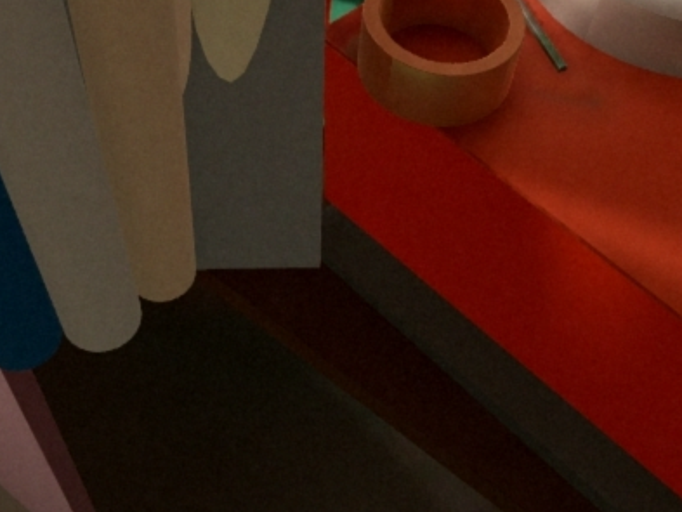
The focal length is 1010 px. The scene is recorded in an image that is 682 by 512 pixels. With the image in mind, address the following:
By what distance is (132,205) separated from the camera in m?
0.674

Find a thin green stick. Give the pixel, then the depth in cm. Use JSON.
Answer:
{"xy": [550, 56], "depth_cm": 64.0}

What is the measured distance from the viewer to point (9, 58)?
0.509 metres

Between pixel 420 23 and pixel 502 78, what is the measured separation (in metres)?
0.088

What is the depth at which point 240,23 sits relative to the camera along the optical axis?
2.039 feet

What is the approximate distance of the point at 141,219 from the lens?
2.258 feet

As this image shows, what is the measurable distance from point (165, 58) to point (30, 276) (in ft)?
0.710

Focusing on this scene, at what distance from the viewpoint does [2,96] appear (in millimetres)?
531

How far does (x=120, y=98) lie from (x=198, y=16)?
87 millimetres

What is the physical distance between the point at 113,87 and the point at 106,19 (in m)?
0.056

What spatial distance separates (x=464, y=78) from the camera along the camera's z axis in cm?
57.4

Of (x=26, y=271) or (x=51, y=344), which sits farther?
(x=51, y=344)

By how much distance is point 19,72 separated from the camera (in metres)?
0.518

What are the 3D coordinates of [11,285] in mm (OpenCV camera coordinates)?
(-216, 19, 681)

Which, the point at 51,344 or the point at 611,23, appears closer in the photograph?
the point at 611,23

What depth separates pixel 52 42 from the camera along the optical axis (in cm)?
51.9

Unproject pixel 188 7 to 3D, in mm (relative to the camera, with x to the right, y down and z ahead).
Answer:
(-91, -149, 612)
